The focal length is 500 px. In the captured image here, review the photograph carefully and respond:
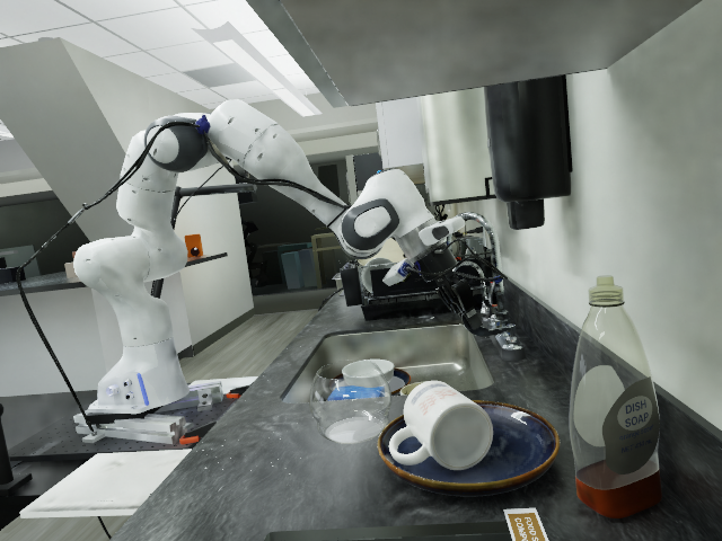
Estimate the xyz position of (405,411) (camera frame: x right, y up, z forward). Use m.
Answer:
(0.058, -0.186, 0.655)

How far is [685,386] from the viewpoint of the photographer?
0.482m

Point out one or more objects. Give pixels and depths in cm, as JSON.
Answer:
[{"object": "clear glass bowl", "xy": [334, 397], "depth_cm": 68.9}, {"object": "white printed mug", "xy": [459, 419], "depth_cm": 58.3}, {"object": "dish soap bottle", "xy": [623, 451], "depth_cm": 47.5}, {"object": "tap spout", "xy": [463, 215], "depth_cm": 111.7}]

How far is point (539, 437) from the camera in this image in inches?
24.97

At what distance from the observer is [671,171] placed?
1.524ft

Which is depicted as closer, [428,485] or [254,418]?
[428,485]

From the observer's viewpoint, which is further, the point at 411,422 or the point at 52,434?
the point at 52,434

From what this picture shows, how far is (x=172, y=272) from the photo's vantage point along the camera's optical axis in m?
1.192

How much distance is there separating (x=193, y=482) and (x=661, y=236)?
62.6cm

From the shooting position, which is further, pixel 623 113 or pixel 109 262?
pixel 109 262

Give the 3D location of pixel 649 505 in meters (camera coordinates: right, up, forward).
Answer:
(0.283, -0.231, 0.490)

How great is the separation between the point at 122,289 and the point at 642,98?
1.009 metres

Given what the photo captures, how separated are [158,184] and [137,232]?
0.174 m

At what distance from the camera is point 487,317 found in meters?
1.325

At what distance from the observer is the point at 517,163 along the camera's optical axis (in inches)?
28.82

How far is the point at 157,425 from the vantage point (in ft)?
3.477

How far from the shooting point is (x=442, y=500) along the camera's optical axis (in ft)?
1.801

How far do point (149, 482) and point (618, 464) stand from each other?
2.578 feet
